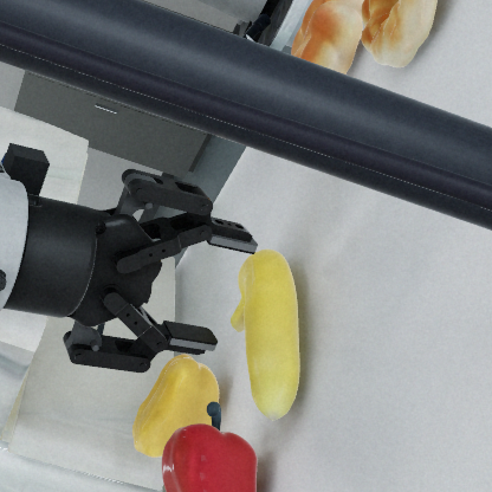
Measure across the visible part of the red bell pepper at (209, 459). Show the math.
Physical span ~ 6.5 cm
Opposite edges: (162, 459), (257, 459)
Span in the image = 257 - 162 = 95 px
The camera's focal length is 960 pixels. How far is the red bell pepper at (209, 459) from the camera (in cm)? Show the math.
Distance from the camera = focal length * physical span / span in the image = 960 * 6.5 / 95 = 65.7 cm
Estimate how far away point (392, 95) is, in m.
0.256
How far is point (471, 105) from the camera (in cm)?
52.0
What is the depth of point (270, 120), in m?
0.221
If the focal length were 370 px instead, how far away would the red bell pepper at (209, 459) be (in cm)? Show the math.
Distance from the camera = focal length * physical span / span in the image = 370 * 6.5 / 95 = 25.3 cm
